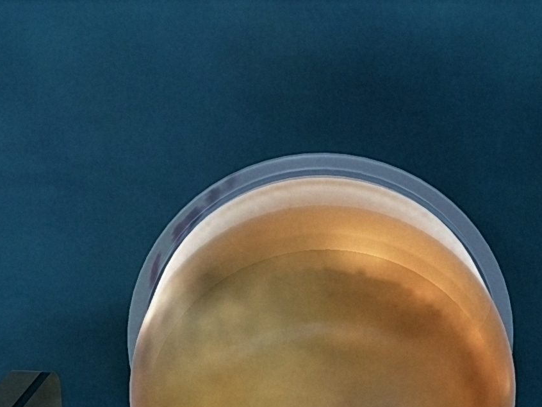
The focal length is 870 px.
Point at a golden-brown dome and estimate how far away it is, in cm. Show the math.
Location: (296, 327)
Edges: (130, 374), (512, 356)
Size in the image = sqrt((512 - 130)**2 + (374 - 356)**2) = 382 px
True size ~ 6.9 cm
Depth = focal length * true size / size in the image = 870 * 6.9 / 382 = 15.7 cm
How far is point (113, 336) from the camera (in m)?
0.195
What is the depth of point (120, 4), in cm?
17.5
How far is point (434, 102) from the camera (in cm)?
18.2
